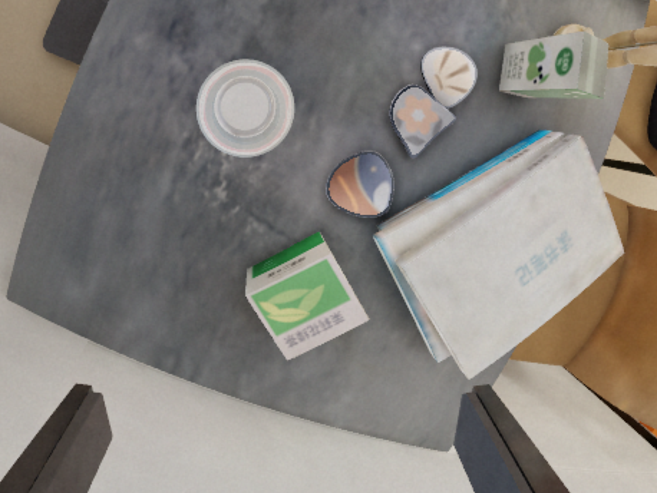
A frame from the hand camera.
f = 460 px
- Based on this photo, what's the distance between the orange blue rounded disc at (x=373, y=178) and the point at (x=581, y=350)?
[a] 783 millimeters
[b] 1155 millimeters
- a
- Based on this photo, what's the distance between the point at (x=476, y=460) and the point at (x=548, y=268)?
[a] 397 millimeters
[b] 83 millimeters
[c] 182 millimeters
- a
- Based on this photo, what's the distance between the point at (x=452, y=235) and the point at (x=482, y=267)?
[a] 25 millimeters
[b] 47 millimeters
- b
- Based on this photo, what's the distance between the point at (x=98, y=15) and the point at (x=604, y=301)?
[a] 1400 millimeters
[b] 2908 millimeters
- a
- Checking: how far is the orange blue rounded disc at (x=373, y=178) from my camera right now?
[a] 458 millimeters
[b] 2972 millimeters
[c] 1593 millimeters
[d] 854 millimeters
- a
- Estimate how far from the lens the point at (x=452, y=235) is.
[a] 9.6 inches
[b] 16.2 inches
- b
